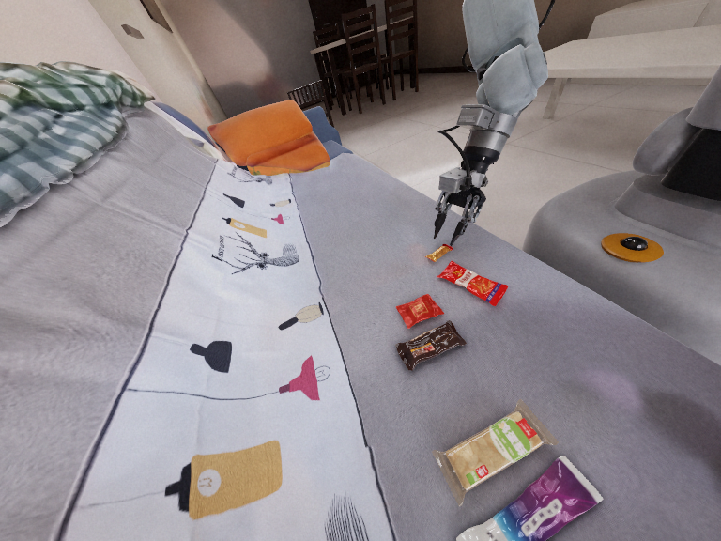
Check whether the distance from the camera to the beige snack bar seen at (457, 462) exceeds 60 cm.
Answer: no
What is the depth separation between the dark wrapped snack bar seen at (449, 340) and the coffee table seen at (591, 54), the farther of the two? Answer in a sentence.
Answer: The depth of the coffee table seen at (591, 54) exceeds that of the dark wrapped snack bar seen at (449, 340) by 72.8 cm.
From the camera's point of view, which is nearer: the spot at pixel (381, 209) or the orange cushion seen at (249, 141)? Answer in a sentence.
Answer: Between the spot at pixel (381, 209) and the orange cushion seen at (249, 141), the lens is nearest to the spot at pixel (381, 209).
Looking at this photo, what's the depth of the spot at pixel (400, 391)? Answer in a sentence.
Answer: The spot at pixel (400, 391) lies at roughly 34.8 cm from the camera.
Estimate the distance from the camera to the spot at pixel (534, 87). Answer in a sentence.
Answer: In camera coordinates, the spot at pixel (534, 87) has a depth of 35.3 cm.
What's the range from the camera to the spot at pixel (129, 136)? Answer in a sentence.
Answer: Relative to the camera, the spot at pixel (129, 136) sits at a depth of 56.2 cm.
